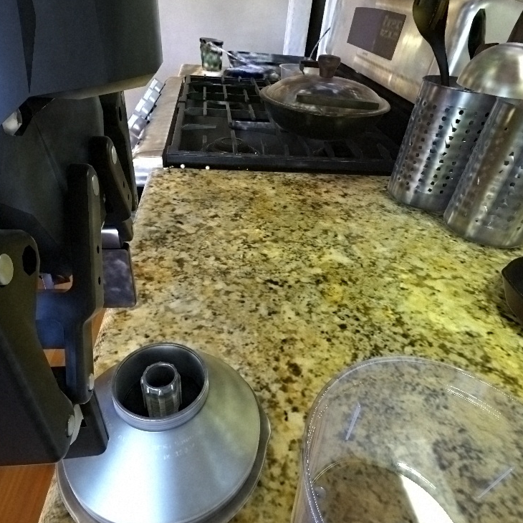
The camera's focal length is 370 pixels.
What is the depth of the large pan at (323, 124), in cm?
74.3
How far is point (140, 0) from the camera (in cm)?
8.1
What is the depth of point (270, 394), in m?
0.31
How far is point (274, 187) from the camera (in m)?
0.64
